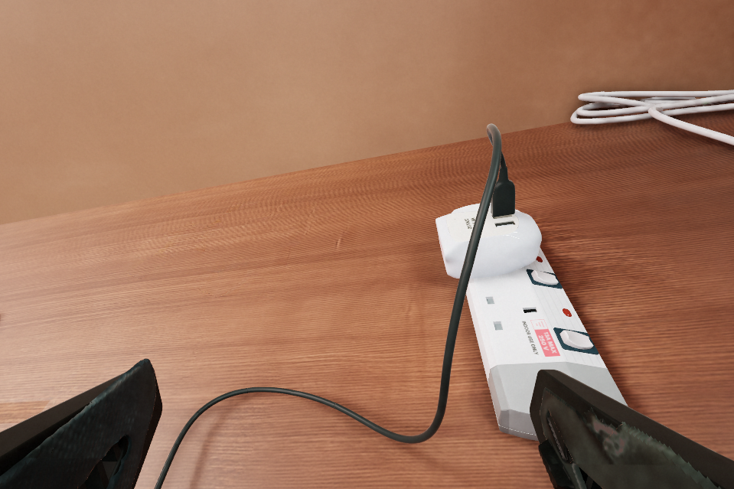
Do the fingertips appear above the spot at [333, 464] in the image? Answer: Yes.
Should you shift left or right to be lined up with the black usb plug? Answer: To reach the black usb plug, the hand has to go right.
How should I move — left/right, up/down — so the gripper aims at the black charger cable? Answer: In the wrist camera view, aligning the jaws with the black charger cable takes a move of 5.4 cm right and 2.8 cm up.
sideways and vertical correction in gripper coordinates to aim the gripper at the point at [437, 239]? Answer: The sideways and vertical offset from the gripper's axis to the point at [437, 239] is 8.9 cm right and 7.3 cm down.
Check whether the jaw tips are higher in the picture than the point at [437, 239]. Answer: No.
